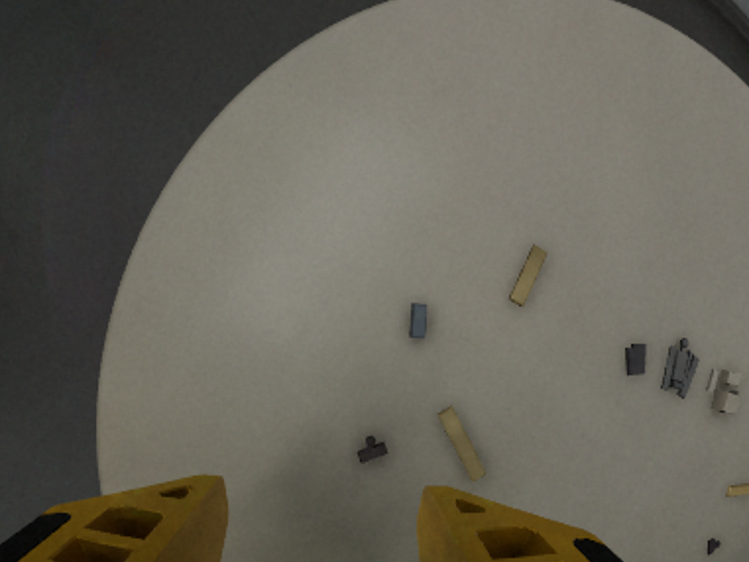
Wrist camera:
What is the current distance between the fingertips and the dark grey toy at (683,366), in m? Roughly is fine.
It's 0.32m.
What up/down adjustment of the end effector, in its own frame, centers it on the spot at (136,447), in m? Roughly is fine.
For the arm to point straight at the spot at (136,447), its up/down shift in the end effector's frame is 0.11m down.
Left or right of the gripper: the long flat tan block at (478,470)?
Pretty sure it's right.
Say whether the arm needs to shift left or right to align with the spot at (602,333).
Easy: right.
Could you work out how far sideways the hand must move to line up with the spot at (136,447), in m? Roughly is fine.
Maybe 0.13m to the left.
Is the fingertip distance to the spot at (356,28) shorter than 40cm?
yes
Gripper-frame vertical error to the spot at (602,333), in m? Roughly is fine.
In the gripper frame, the vertical correction needed to align with the spot at (602,333) is 0.05m down.
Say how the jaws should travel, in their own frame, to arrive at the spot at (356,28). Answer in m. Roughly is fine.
Shift 0.01m to the right, 0.15m up and 0.27m forward.
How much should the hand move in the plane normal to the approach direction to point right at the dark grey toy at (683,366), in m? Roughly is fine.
Move 0.26m to the right and 0.06m down.
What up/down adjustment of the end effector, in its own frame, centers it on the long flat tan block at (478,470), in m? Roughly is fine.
Move the gripper 0.12m down.
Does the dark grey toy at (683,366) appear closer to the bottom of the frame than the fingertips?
No.
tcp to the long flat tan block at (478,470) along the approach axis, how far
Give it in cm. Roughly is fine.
Estimated 14cm.
